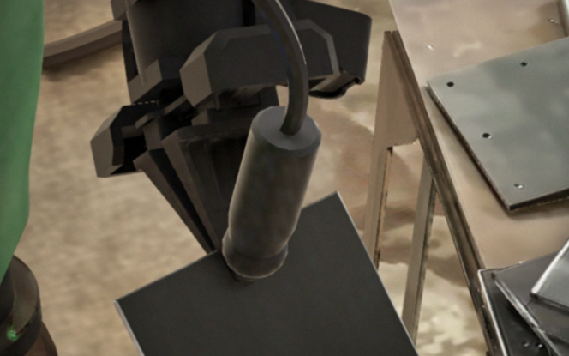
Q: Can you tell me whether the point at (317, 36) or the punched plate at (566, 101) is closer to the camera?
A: point at (317, 36)
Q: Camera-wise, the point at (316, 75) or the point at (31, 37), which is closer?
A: point at (31, 37)
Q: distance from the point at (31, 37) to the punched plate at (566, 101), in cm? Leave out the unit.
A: 70.4
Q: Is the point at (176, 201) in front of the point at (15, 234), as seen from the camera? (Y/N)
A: N
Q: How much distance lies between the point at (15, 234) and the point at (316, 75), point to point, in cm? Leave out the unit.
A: 20.0
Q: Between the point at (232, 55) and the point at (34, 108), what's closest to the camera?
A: point at (34, 108)
